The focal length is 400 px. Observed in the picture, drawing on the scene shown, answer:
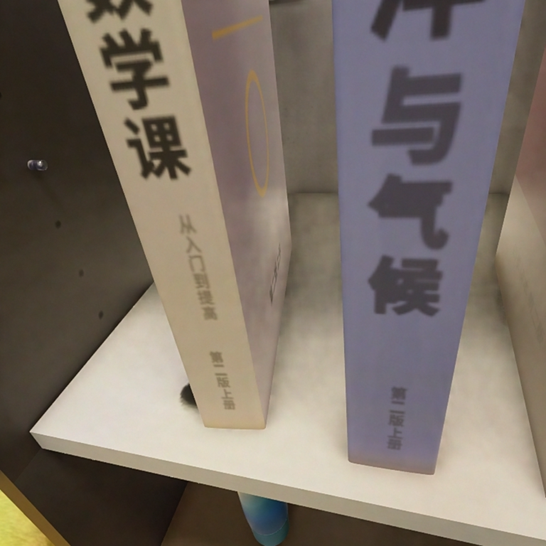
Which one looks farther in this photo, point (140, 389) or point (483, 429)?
point (140, 389)

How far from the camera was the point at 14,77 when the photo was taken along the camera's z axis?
7.09 inches

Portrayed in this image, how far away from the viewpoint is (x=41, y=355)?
0.667 ft

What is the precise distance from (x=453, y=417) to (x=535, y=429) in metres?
0.031

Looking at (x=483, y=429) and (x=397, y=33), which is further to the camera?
(x=483, y=429)

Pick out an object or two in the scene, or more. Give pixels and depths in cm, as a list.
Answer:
- thick hardcover book (427, 145): 8.7 cm

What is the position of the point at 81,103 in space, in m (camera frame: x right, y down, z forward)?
(-0.106, -0.094, 0.219)

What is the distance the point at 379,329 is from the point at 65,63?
0.684 feet

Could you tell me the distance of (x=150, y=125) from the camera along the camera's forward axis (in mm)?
108

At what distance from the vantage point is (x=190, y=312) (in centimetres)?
14.6

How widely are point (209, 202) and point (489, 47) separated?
7.8 cm

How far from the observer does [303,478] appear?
164 mm

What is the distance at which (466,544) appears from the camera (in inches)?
12.13

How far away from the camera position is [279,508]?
0.296 m

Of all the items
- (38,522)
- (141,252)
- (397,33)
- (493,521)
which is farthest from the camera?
(141,252)

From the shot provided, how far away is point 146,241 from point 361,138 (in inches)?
3.02

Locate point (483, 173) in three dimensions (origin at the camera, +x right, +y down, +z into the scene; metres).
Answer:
(0.047, -0.022, 0.089)

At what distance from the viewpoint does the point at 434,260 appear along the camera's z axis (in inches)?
4.07
